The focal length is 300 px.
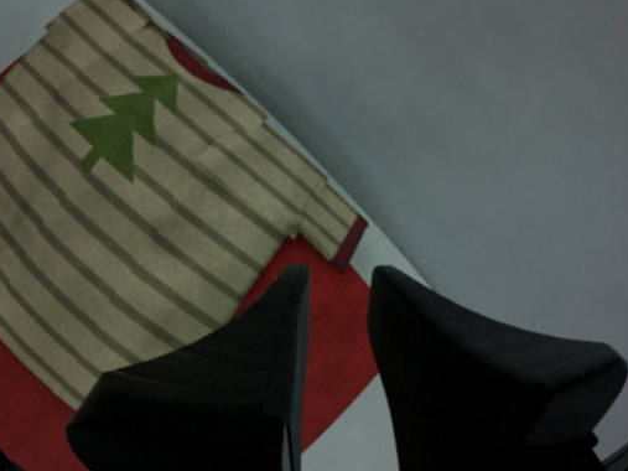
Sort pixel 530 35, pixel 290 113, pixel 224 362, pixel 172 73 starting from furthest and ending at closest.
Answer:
pixel 290 113
pixel 172 73
pixel 530 35
pixel 224 362

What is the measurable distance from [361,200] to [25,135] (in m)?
0.372

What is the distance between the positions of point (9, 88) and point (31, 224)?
13.7 cm

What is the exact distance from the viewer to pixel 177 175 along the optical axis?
0.191 meters

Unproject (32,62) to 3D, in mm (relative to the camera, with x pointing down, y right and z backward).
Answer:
(-153, -248, -149)

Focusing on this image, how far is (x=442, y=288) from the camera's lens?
1.308 ft

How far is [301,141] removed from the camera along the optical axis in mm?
372

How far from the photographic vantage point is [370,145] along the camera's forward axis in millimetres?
295

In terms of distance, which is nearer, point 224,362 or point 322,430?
point 224,362

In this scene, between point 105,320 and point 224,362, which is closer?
point 224,362

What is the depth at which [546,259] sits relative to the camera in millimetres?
227

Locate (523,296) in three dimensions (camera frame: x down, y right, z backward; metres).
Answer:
(0.071, 0.243, -0.285)

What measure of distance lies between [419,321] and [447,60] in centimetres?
19.7

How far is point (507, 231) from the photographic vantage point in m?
0.245

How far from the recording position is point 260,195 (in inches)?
8.02

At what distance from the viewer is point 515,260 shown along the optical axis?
0.855 ft

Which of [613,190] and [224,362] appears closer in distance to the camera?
[224,362]

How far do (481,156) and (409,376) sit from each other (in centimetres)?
21.7

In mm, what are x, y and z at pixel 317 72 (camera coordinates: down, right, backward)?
(-158, 4, -262)

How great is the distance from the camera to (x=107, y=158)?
6.87 inches

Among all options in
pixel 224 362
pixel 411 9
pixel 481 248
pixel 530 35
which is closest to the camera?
pixel 224 362

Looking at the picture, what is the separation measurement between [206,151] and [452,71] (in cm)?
18.3

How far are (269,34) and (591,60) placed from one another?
27.9 cm
